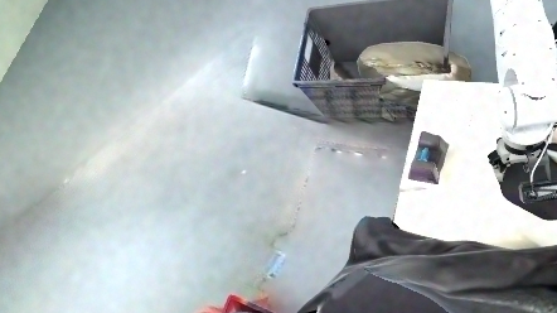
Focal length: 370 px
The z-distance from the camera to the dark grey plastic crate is 6 ft.
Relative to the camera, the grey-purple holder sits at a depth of 3 ft.
